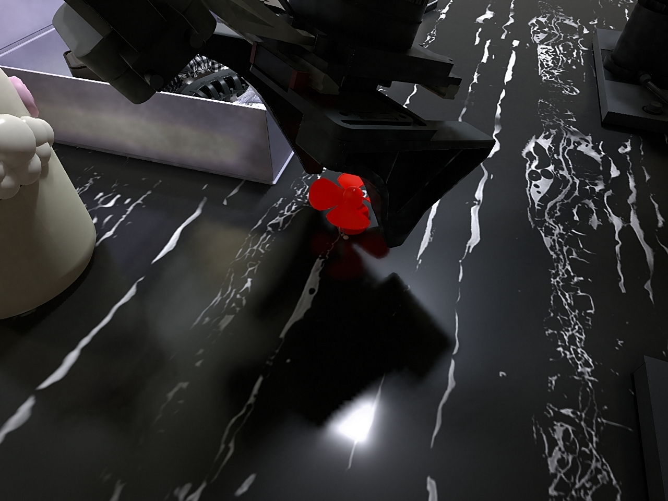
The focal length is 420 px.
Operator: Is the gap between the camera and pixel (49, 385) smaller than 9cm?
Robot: no
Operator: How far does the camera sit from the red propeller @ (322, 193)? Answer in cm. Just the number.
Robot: 27.0
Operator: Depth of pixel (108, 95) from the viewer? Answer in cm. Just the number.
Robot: 29.6
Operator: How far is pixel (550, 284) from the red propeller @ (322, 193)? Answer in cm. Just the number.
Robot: 15.0
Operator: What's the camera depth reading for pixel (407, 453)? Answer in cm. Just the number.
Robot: 18.5
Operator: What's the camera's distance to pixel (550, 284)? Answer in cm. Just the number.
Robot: 25.1
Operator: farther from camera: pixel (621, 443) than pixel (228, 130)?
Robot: no
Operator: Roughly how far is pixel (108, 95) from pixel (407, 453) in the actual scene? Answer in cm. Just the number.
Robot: 29.8
